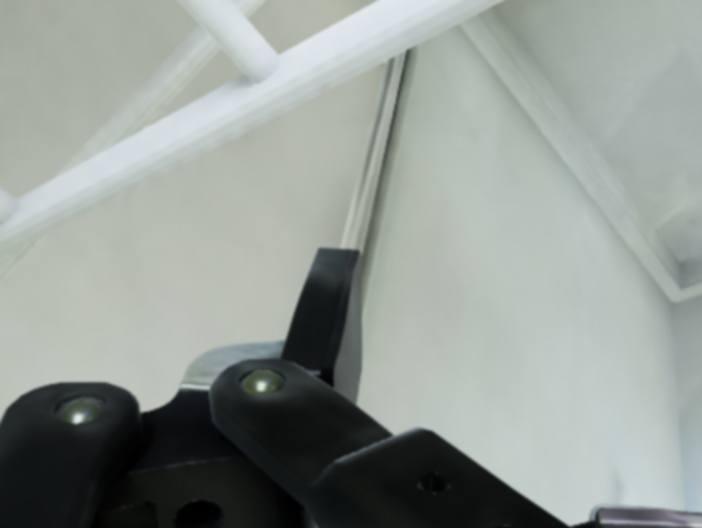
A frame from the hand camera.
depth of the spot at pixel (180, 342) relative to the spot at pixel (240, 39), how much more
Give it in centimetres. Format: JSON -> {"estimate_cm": 46.1}
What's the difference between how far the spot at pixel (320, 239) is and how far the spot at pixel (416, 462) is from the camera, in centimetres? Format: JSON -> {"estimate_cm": 80.7}
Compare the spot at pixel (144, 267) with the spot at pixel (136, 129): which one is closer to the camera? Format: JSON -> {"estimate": "spot at pixel (136, 129)"}
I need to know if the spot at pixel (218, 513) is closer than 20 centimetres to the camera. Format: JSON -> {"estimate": true}
